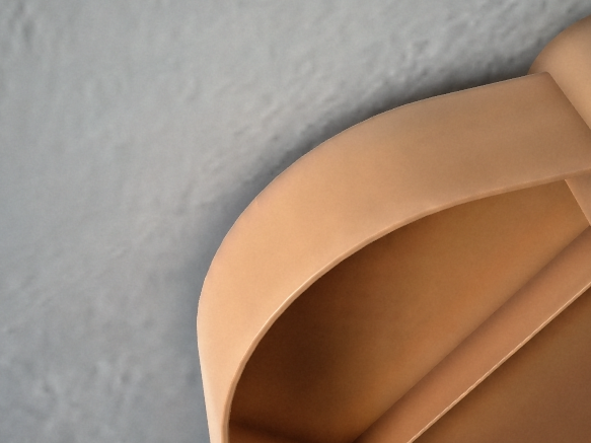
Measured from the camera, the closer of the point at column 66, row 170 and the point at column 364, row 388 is the point at column 66, row 170.
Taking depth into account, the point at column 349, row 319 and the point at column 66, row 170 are 9.1 cm apart.
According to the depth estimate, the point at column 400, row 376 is 45.7 cm from the camera.
